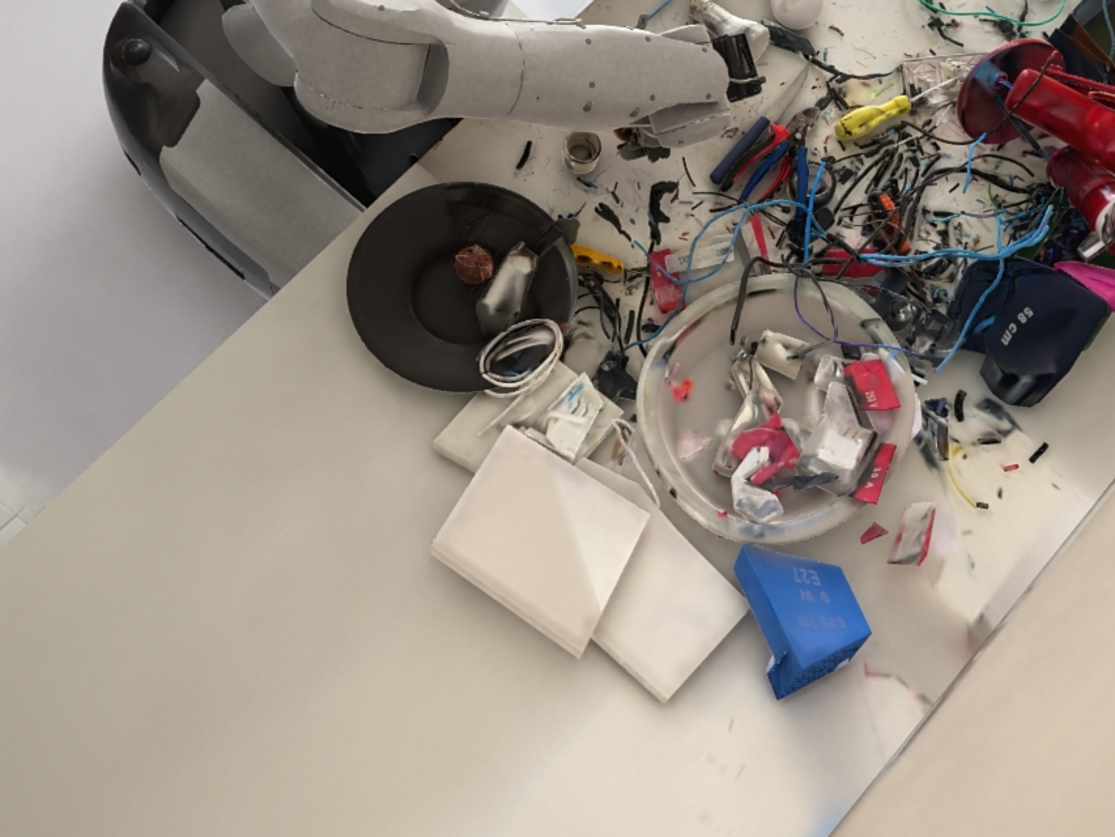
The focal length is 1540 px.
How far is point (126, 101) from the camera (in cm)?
237.0
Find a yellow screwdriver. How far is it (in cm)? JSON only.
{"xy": [862, 119], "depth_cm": 177.0}
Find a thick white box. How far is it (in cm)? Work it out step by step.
Location: (550, 574)
Opposite edges: (465, 491), (615, 587)
Apparent span = sqrt((615 - 465)^2 + (587 - 491)^2) = 178 px
Real span: about 17.7 cm
Distance from the camera = focal length * real span / apparent span = 1540 * 17.7 / 178 = 153.1 cm
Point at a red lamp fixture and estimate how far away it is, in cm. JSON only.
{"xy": [1089, 123], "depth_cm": 169.4}
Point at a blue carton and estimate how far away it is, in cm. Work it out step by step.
Location: (791, 620)
Opposite edges: (778, 551), (827, 673)
Apparent span = sqrt((827 - 778)^2 + (673 - 551)^2) = 131 px
Real span: about 13.3 cm
Distance from the camera = focal length * real span / apparent span = 1540 * 13.3 / 131 = 156.4 cm
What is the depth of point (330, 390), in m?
1.632
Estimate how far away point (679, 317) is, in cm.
165.2
